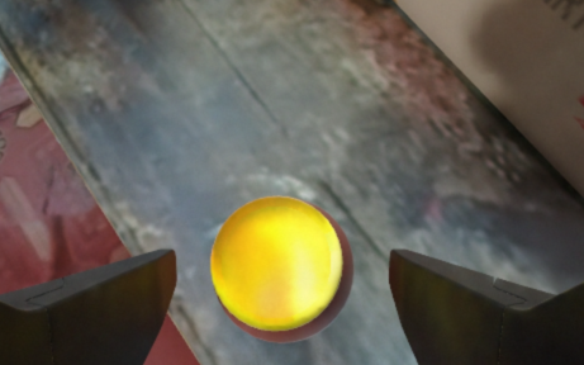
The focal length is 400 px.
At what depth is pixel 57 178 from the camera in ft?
3.521

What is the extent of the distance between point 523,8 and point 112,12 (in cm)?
26.6

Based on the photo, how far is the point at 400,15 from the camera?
11.19 inches

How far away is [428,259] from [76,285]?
7.6 centimetres

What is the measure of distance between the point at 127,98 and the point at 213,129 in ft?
0.212

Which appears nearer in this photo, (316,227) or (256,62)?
(316,227)

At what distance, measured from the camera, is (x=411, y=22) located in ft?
0.928

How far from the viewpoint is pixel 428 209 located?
0.821 ft

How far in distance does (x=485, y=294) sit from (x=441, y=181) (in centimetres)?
19.9

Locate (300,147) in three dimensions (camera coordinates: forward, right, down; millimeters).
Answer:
(261, 6, -23)

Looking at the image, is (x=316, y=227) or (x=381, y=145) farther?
(x=381, y=145)

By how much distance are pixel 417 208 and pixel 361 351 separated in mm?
92

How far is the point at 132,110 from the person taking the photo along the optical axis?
0.268 m

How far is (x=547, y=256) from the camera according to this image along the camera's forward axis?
24.3 cm

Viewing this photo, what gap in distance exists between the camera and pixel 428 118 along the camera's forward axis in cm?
26.5

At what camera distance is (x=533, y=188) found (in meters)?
0.254

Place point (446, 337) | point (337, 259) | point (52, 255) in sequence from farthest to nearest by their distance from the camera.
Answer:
point (52, 255), point (337, 259), point (446, 337)

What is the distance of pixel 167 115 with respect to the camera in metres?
0.267

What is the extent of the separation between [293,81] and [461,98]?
115 mm

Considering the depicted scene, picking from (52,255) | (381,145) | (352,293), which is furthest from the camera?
(52,255)

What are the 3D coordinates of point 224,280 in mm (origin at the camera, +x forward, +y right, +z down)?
(99, -17, 25)

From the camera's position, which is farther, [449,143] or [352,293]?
[449,143]

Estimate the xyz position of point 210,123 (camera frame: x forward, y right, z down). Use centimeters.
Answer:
(26.5, -5.4, -4.0)
